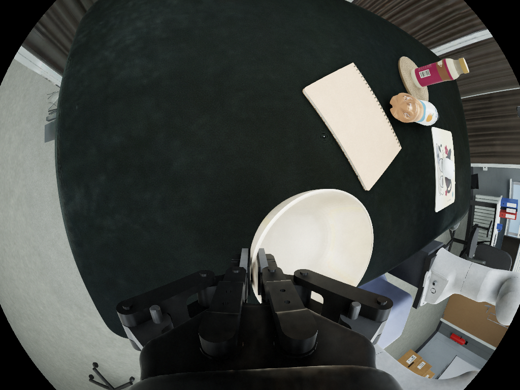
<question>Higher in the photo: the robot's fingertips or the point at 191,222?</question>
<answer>the point at 191,222</answer>
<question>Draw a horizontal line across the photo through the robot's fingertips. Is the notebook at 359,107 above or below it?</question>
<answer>above</answer>
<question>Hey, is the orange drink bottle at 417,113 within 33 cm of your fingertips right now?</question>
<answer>no</answer>
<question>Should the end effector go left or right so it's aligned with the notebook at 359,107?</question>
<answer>right</answer>
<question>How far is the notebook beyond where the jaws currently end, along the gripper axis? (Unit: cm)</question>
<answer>17.1 cm</answer>
